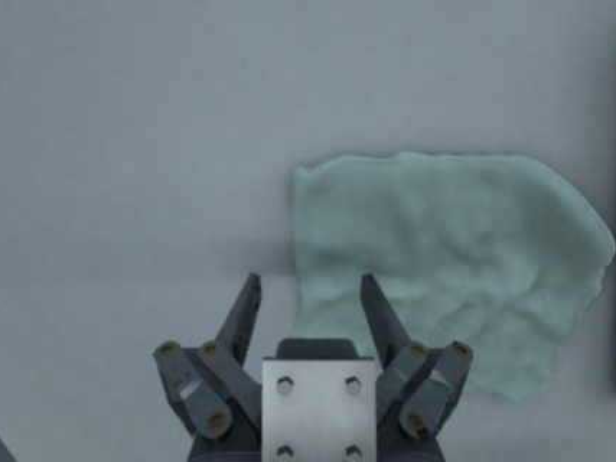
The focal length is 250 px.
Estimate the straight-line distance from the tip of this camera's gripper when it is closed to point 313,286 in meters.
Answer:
0.011

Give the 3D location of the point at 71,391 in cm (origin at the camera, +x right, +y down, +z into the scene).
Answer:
(-25.2, 17.2, 26.4)

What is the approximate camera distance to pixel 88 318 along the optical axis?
8.98 inches

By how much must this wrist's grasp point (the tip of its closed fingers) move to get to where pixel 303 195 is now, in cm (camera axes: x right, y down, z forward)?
(-0.5, -6.1, -1.8)

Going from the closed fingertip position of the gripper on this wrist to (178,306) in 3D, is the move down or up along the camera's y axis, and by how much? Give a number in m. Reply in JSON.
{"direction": "down", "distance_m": 0.032}

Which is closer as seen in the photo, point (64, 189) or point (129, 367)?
point (64, 189)

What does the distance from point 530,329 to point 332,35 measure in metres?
0.292

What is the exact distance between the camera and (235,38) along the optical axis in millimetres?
151

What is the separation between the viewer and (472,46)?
153 millimetres

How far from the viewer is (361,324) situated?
22.3 cm

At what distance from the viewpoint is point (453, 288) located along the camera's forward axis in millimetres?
204

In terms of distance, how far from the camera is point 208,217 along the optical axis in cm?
19.3

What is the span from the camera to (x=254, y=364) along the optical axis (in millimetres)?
250

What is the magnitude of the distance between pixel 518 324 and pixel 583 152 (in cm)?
14.7

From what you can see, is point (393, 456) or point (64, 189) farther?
point (64, 189)

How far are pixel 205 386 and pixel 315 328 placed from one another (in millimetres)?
143

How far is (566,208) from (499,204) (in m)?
0.042

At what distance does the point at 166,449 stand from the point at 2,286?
252mm

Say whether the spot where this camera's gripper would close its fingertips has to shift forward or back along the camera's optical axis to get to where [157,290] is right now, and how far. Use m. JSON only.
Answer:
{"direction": "forward", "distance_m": 0.024}

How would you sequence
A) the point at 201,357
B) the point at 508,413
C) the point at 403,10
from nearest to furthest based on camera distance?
the point at 201,357
the point at 403,10
the point at 508,413

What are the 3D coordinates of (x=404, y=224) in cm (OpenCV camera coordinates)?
(7.1, -0.5, 18.3)

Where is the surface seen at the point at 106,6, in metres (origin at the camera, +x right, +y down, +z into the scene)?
(-0.118, -0.131, 0.145)

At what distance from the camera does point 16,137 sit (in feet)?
0.562

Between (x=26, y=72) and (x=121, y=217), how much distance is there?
10.2 cm

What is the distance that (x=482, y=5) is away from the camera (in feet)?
0.478

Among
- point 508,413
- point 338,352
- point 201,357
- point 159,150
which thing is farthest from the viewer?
point 508,413

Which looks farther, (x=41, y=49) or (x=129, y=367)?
(x=129, y=367)
